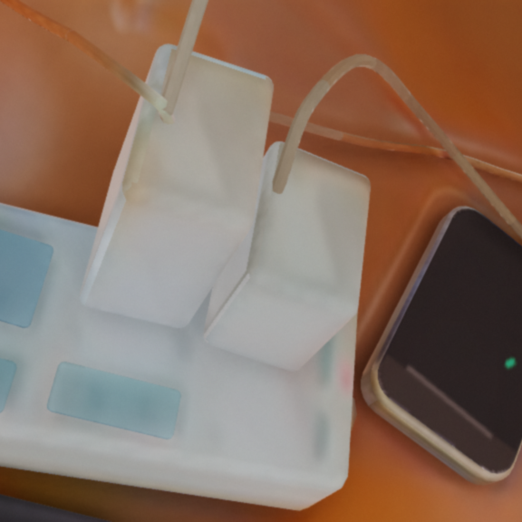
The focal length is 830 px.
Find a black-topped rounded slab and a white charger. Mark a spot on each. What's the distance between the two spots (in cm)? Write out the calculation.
Black-topped rounded slab: at (497, 294), depth ~ 30.5 cm
White charger: at (178, 236), depth ~ 18.5 cm
Difference across the image ~ 10.4 cm
Depth difference = 30.5 - 18.5 = 12.0 cm
Distance = sqrt(difference across the image**2 + depth difference**2) = sqrt(10.4**2 + 12.0**2) = 15.9 cm
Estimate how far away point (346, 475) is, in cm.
22.8
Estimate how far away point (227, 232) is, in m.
0.183
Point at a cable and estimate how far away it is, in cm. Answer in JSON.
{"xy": [284, 176], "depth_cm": 20.7}
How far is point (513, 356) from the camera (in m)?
0.295
